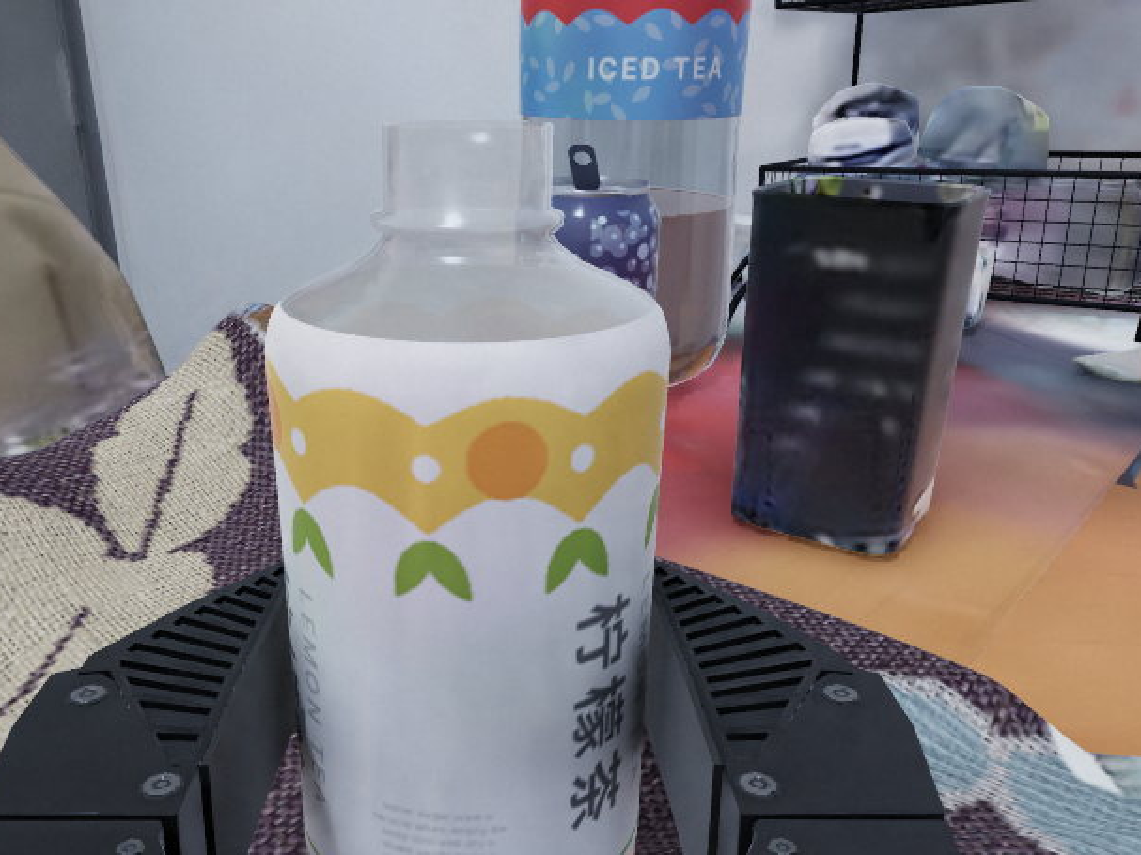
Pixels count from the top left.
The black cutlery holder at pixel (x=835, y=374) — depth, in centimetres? 34.3 cm
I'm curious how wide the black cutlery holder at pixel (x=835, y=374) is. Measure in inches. 3.0 in
